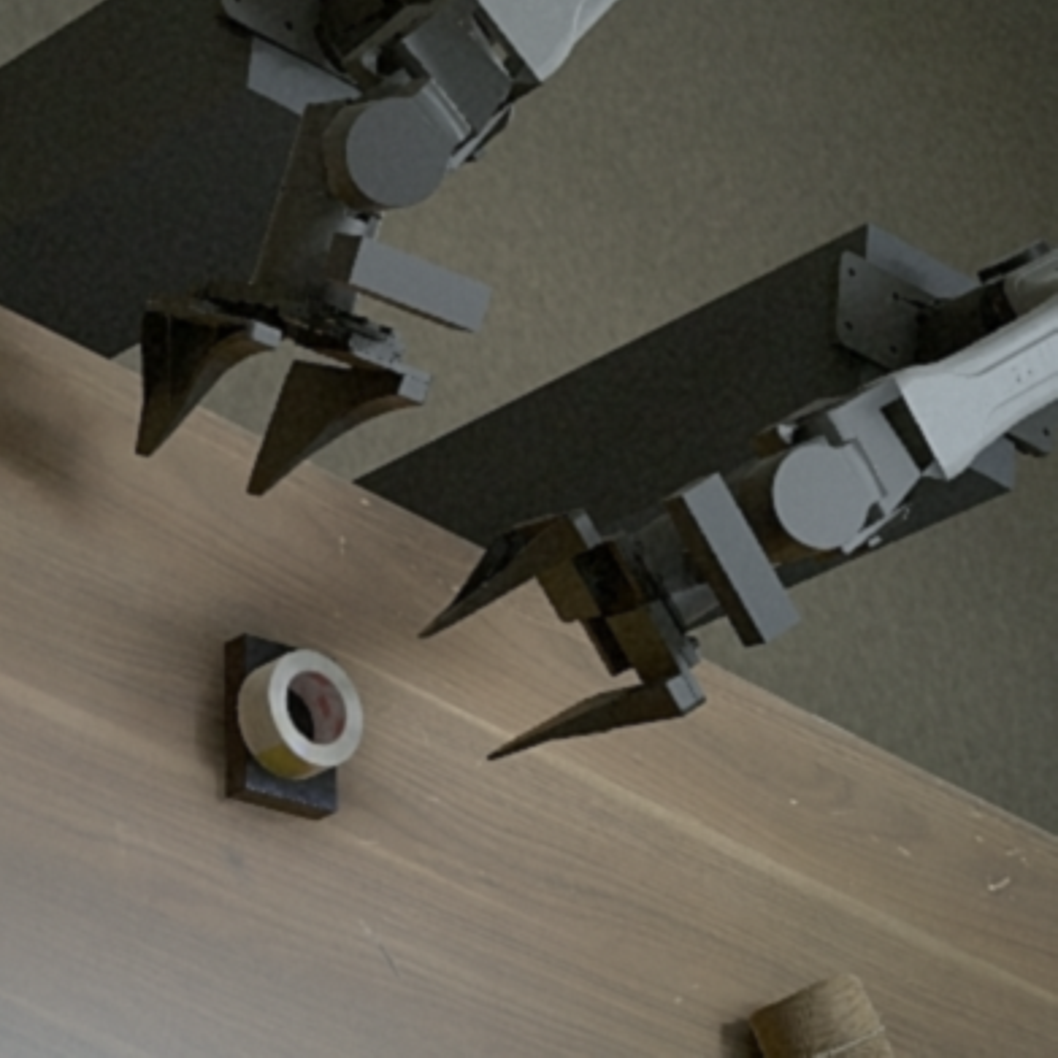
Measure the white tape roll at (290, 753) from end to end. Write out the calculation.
True span ≈ 6.6 cm
Opposite edges: (275, 660), (324, 770)
Span in the image = √((324 - 275)² + (770 - 660)²) = 120 px
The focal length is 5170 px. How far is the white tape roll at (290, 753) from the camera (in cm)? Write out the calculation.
Depth = focal length × true span / span in the image = 5170 × 6.6 / 120 = 284.4 cm
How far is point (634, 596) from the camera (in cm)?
278.8
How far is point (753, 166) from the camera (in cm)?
467.2
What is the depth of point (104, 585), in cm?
284.0
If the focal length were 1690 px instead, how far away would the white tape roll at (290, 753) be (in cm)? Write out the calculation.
Depth = focal length × true span / span in the image = 1690 × 6.6 / 120 = 93.0 cm
